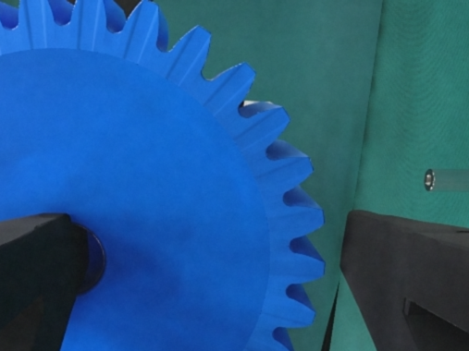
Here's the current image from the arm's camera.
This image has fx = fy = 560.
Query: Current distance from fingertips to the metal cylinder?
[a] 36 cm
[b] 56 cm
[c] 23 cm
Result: [c] 23 cm
